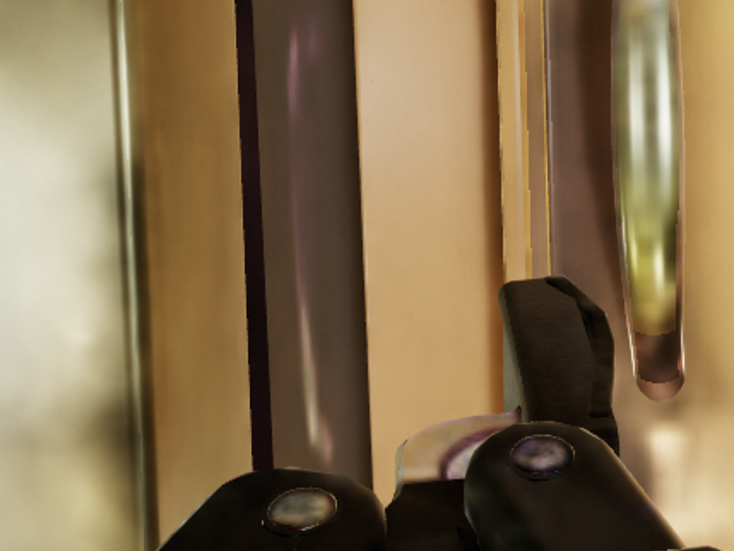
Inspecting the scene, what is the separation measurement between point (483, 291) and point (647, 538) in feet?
0.588

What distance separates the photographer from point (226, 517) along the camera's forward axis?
115 millimetres

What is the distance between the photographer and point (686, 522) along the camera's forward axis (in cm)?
25.7

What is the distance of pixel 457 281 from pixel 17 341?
0.342ft

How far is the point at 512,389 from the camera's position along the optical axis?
15.9cm

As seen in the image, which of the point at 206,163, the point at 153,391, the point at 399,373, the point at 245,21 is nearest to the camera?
the point at 153,391

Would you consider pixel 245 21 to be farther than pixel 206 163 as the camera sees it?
Yes

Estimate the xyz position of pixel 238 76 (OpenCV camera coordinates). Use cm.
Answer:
(-2.0, -3.1, 24.7)

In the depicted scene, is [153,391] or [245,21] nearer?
[153,391]

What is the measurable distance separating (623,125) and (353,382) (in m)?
0.092

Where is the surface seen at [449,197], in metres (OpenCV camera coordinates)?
(0.015, -0.014, 0.287)

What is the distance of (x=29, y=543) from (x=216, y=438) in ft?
0.106

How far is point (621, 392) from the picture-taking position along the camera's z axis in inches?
10.16

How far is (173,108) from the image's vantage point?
0.211 meters

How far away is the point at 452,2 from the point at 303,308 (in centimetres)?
6.2

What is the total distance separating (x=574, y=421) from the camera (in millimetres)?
131

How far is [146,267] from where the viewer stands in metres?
0.201

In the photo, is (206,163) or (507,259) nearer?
(206,163)

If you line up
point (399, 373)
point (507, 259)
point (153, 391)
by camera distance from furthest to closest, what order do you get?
point (399, 373) → point (507, 259) → point (153, 391)

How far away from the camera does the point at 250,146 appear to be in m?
0.247

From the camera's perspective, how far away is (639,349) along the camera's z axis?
0.812 feet

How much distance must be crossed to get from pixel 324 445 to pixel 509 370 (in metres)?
0.125

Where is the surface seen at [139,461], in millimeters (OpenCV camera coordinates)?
(-29, 23, 201)
